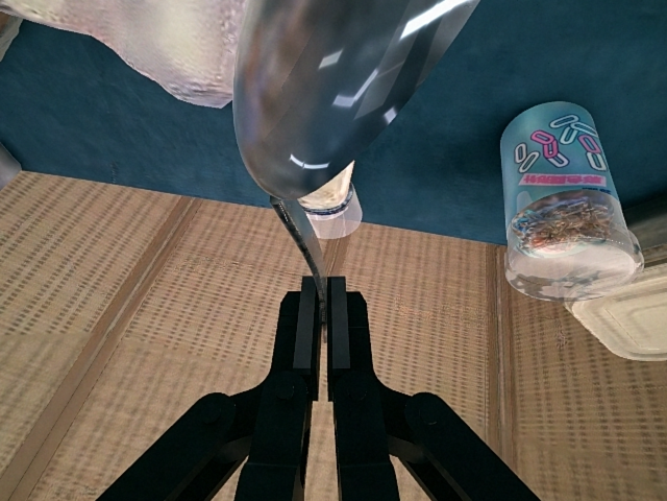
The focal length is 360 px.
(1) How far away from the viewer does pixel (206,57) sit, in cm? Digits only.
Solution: 20.3
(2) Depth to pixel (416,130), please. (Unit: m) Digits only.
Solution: 0.268
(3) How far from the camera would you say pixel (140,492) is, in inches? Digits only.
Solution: 3.1
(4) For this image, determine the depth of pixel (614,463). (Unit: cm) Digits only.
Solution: 65.0
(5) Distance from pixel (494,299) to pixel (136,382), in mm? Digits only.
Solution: 976
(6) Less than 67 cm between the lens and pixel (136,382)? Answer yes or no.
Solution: No
